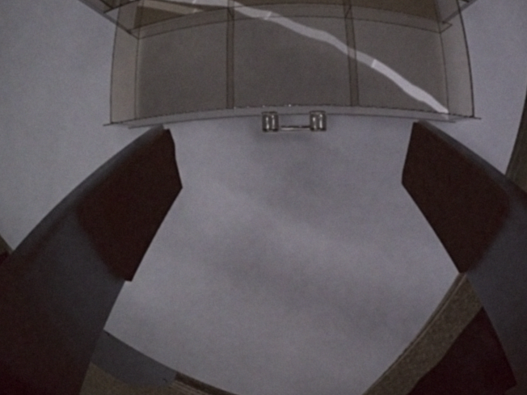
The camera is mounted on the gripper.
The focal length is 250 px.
[INFO] pixel column 266, row 219 z-depth: 157 mm.
[INFO] pixel column 30, row 76 or pixel column 392, row 221 closer to end-of-arm tool: Pixel column 392, row 221.
[INFO] lateral correction for pixel column 266, row 219: Left.
